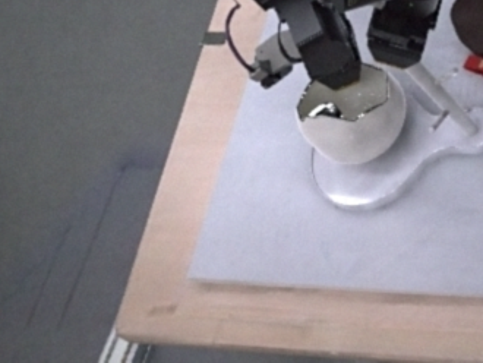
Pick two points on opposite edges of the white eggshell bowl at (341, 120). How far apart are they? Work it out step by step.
Actual size ≈ 13.6 cm
Edges: (301, 133), (405, 98)
Size in pixels = √((405 − 301)² + (133 − 98)²) = 110 px
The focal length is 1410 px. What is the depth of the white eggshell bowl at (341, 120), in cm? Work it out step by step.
Distance = focal length × actual size ÷ size in pixels = 1410 × 13.6 ÷ 110 = 174.3 cm
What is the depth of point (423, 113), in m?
1.78
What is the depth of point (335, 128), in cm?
171.1
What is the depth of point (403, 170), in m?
1.75
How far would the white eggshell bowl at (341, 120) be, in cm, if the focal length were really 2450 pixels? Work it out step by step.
Distance = focal length × actual size ÷ size in pixels = 2450 × 13.6 ÷ 110 = 302.9 cm
